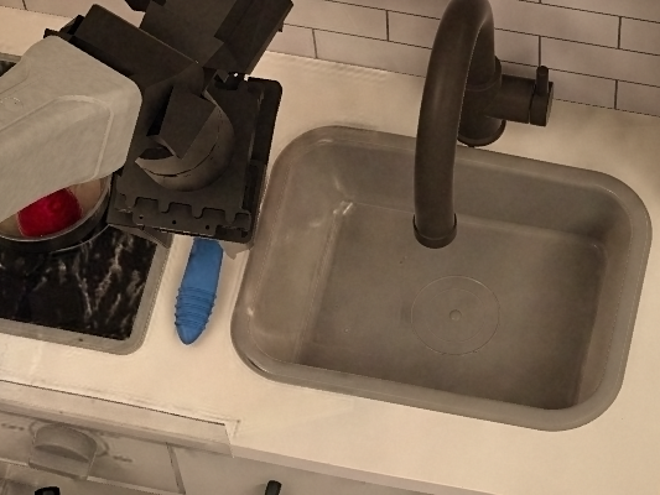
Question: Estimate depth: the spot at pixel x=619, y=245. (in m)
Answer: 1.82m.

Question: Under 1m from the camera, the spot at pixel x=515, y=324?
Answer: No.

Question: What distance is the spot at pixel x=21, y=370 from the camera at? (in m)
Answer: 1.78m.

Question: Can you tell how far the black tap located at x=544, y=90 is from the camera? (in m)
Answer: 1.78m.

Question: Range to the oven knob located at x=74, y=448? (in m)
Answer: 1.80m.

Question: How far apart, point to point, are the oven knob located at x=74, y=448 and the blue handled fork located at x=199, y=277? (in m)
Answer: 0.14m.

Question: Determine whether the blue handled fork located at x=199, y=277 is positioned at a distance of less than 3m from the camera.
Answer: Yes.

